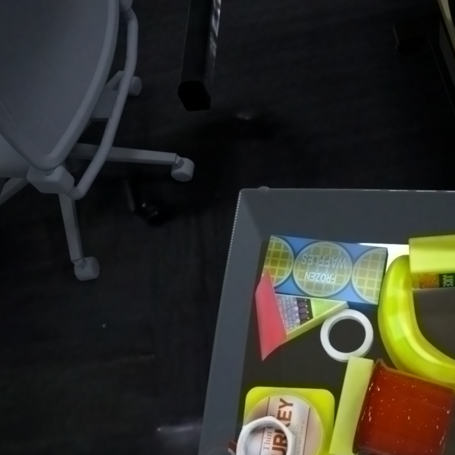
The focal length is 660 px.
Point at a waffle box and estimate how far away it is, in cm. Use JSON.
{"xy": [310, 257], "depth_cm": 74.1}
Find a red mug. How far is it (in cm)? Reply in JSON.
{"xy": [408, 422], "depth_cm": 58.7}
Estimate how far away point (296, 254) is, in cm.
74.5
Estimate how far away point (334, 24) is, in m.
2.044
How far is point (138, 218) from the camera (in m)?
1.863
